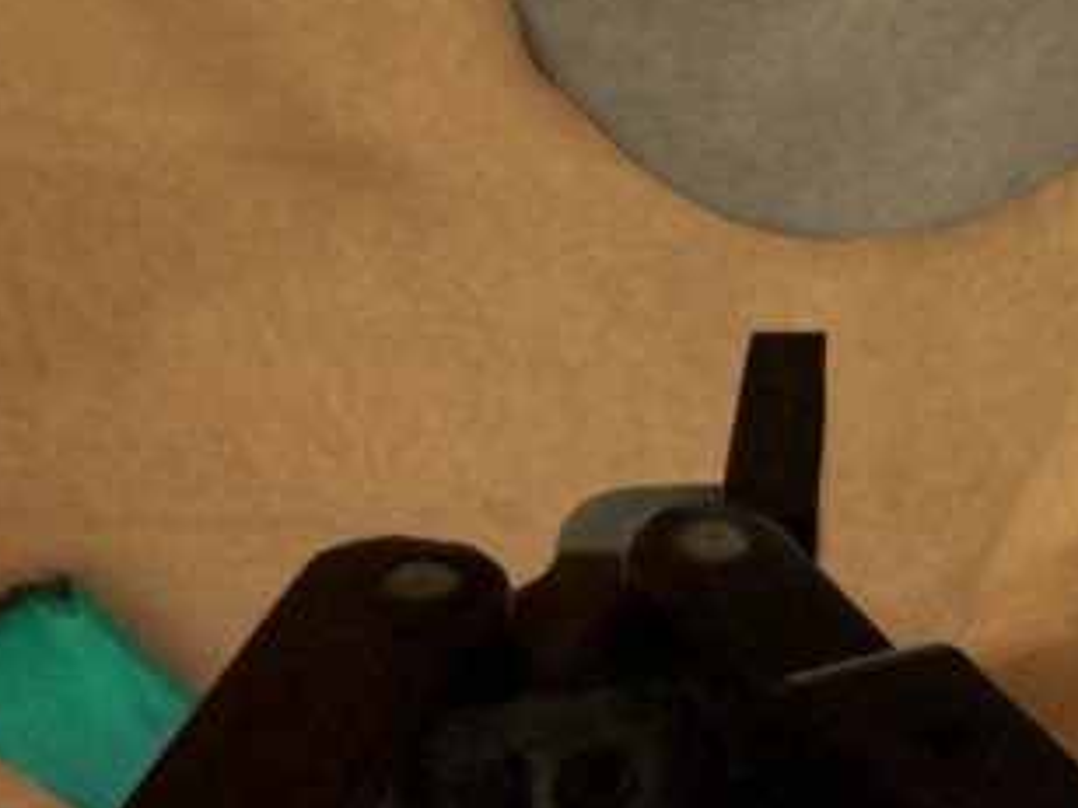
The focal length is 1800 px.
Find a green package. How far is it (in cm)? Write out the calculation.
Position in the image: (12, 673)
Edge pixels: (0, 758), (108, 614)
Apparent span = sqrt((108 - 0)^2 + (758 - 614)^2) = 180 px
True span: about 3.0 cm
Depth = focal length * true span / apparent span = 1800 * 3.0 / 180 = 30.0 cm
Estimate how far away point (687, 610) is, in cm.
11.0
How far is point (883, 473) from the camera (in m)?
0.365
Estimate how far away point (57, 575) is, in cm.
29.4
